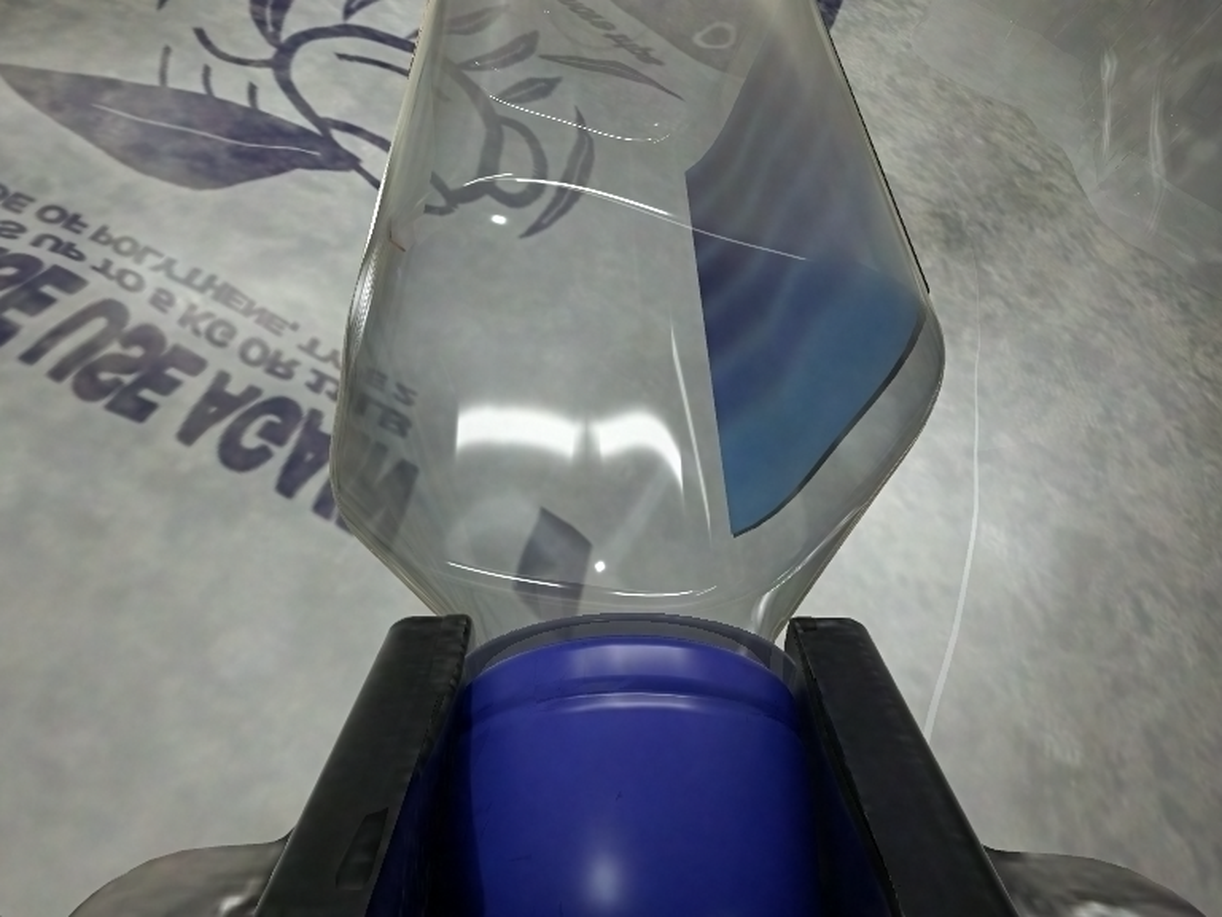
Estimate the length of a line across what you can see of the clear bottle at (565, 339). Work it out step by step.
Actual span ≈ 5.6 cm
Edges: (345, 333), (945, 351)
Span in the image = sqrt((945 - 345)^2 + (351 - 333)^2) = 600 px
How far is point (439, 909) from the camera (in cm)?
6.2
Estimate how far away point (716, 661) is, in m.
0.066
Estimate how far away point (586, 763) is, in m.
0.059
